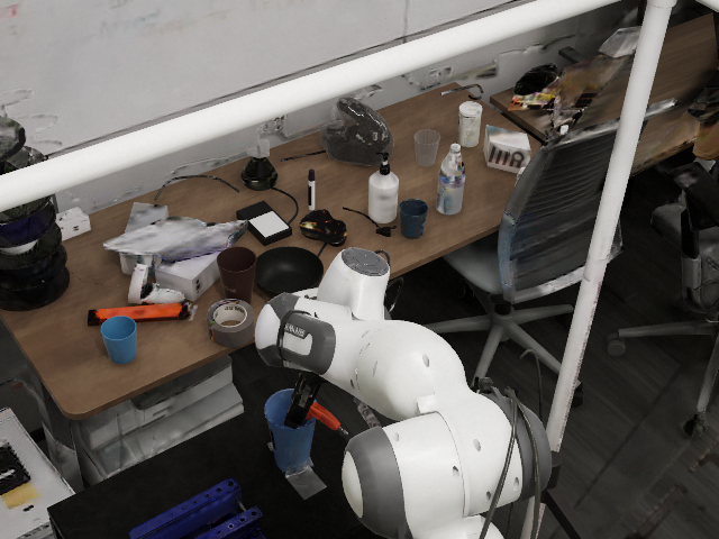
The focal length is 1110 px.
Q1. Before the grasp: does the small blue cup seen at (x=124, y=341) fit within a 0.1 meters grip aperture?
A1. Yep.

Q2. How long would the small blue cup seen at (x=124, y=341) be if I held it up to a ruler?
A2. The physical length of the small blue cup seen at (x=124, y=341) comes to roughly 0.10 meters.

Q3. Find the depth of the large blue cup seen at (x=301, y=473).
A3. The large blue cup seen at (x=301, y=473) is at a depth of 1.92 meters.

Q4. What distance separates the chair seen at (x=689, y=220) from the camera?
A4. The image puts the chair seen at (x=689, y=220) at a depth of 3.01 meters.

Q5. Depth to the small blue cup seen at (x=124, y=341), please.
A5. The small blue cup seen at (x=124, y=341) appears at a camera distance of 2.40 meters.

